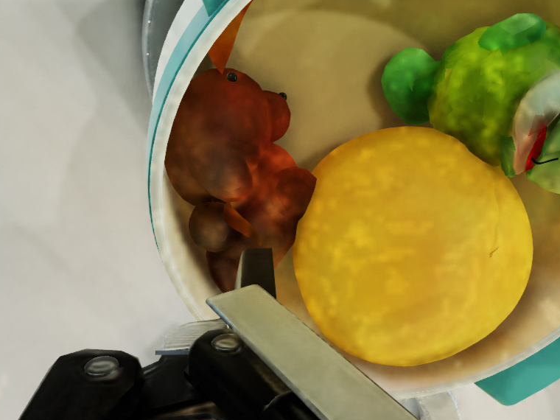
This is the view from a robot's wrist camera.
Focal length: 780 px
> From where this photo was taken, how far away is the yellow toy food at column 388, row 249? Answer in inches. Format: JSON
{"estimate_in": 7.2}
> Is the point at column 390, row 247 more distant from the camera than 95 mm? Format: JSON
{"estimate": true}
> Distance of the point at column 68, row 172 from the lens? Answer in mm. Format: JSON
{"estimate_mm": 251}
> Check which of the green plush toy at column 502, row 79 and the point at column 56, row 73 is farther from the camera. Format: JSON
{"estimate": "point at column 56, row 73"}
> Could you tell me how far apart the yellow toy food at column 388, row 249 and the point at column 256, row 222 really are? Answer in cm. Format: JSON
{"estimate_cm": 3.7}
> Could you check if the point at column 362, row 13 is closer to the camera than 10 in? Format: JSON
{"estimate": true}
